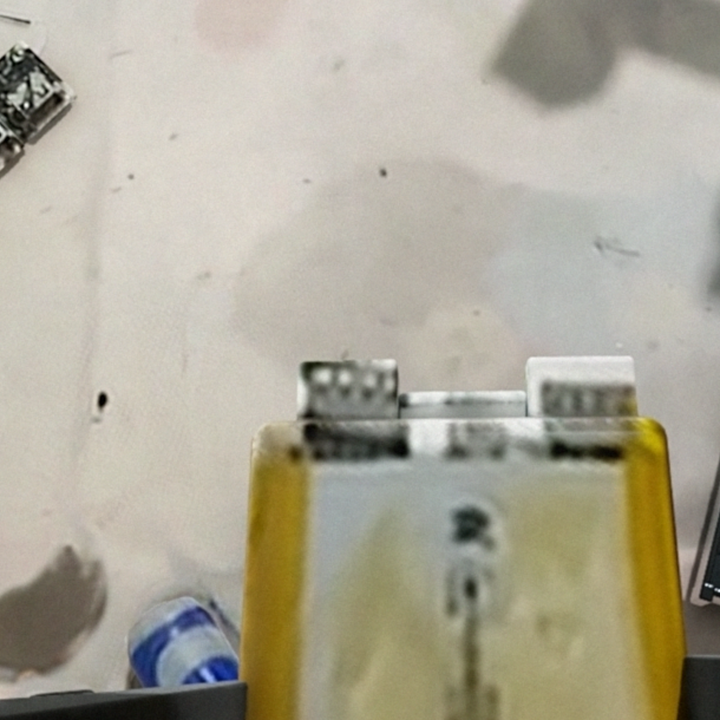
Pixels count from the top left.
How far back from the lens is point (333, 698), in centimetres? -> around 10.8 centimetres
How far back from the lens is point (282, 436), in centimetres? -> around 11.7 centimetres
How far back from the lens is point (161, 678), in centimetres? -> around 20.2 centimetres
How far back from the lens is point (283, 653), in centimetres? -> around 11.0 centimetres
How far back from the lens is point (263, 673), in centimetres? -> around 10.9 centimetres
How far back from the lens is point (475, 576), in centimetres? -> around 11.0 centimetres
